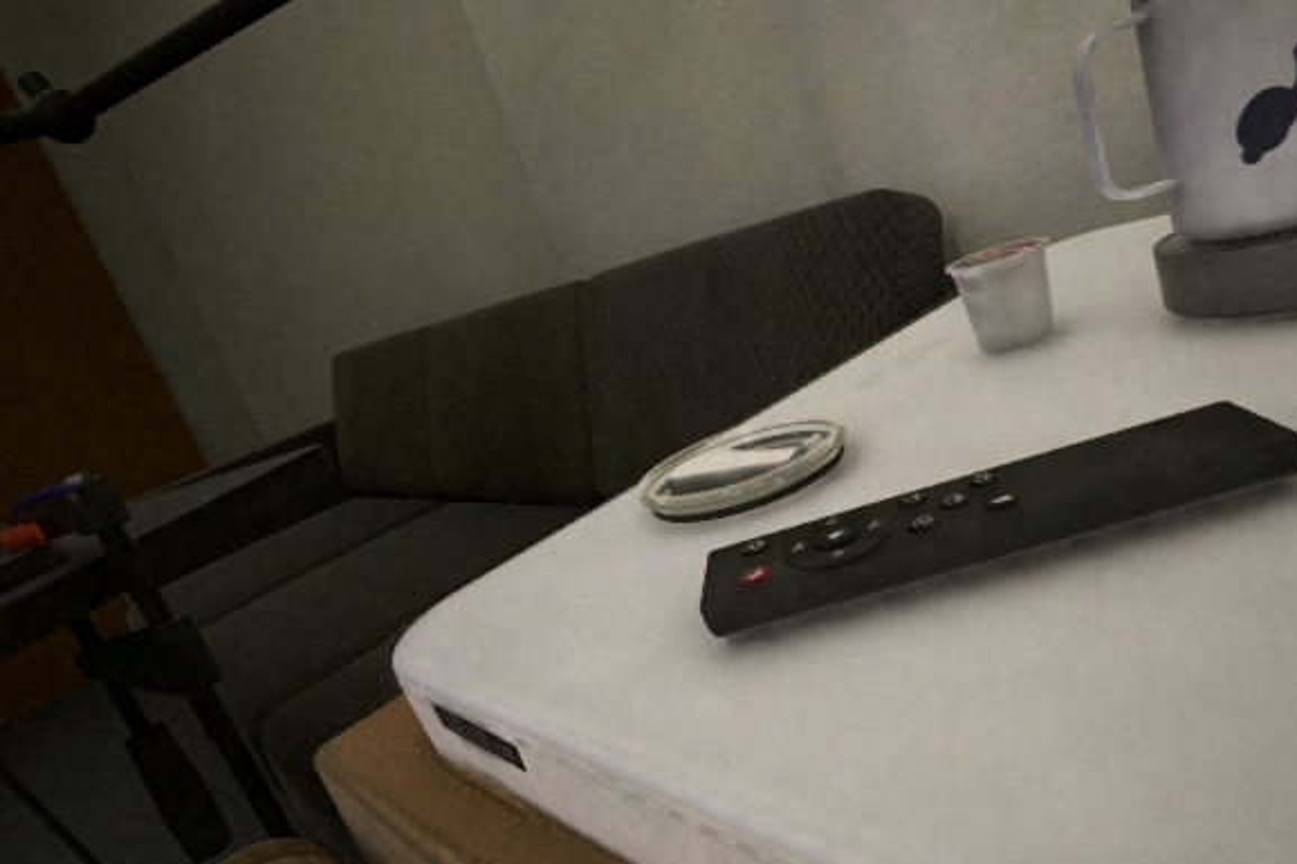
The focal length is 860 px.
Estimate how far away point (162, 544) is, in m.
0.471
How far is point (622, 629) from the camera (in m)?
0.262
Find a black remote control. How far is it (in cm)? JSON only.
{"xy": [1060, 499], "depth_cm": 21.2}
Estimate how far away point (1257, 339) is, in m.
0.315
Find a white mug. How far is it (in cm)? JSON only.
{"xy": [1233, 84], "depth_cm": 30.9}
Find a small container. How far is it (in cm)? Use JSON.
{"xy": [992, 283], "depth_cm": 40.2}
